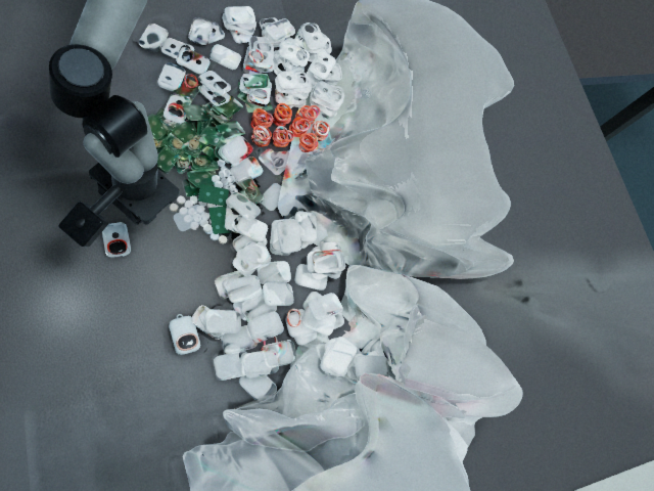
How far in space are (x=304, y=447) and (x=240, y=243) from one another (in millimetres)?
327

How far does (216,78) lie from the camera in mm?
1028

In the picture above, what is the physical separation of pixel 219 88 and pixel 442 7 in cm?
41.8

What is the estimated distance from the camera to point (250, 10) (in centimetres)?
107.9

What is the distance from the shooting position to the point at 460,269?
0.942 metres

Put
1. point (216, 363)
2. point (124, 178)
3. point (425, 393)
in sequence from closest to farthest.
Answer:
point (124, 178) → point (425, 393) → point (216, 363)

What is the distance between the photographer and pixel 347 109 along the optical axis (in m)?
1.086

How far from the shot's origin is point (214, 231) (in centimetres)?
93.8

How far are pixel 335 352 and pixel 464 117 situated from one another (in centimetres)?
40.3

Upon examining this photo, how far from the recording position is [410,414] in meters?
0.776

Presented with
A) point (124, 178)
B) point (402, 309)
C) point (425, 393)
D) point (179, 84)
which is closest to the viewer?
point (124, 178)

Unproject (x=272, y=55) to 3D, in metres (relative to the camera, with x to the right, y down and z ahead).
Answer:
(-0.096, -0.334, 1.046)

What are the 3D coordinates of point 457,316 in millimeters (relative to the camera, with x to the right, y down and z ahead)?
(205, 112, 934)

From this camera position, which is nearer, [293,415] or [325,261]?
[293,415]

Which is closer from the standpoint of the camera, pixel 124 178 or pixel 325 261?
pixel 124 178

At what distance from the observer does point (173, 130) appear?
0.971m

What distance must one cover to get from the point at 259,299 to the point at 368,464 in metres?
0.302

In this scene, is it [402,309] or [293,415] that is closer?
[293,415]

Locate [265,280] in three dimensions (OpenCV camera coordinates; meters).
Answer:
(-0.097, 0.055, 0.933)

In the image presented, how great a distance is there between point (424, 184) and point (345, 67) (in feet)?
1.277

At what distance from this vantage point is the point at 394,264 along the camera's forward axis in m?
0.964

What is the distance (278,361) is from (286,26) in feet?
2.003

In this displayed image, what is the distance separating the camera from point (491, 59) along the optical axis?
103.6 centimetres
